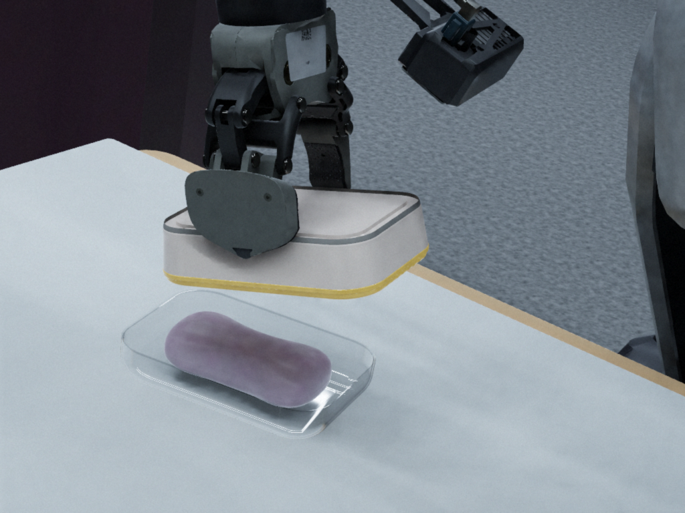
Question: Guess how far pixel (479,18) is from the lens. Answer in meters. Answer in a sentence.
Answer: The camera sees pixel (479,18) at a depth of 0.839 metres.

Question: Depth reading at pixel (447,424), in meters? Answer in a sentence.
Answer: From where the picture was taken, pixel (447,424) is about 0.945 metres away.

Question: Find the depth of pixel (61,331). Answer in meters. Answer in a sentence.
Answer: The range from the camera to pixel (61,331) is 0.979 metres.

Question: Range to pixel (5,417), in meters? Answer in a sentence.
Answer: The camera's distance to pixel (5,417) comes out to 0.886 metres.

